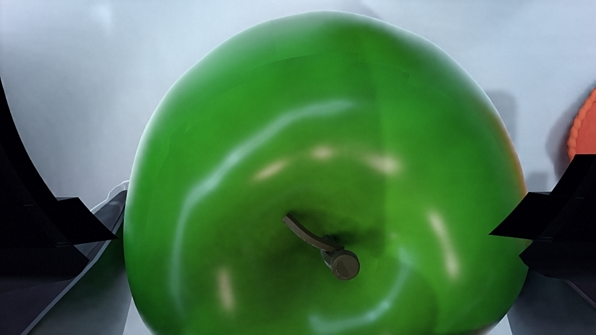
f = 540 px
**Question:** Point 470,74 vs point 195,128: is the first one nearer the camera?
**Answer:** No.

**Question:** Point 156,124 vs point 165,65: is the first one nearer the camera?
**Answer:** Yes.

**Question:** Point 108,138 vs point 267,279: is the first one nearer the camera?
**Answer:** No.

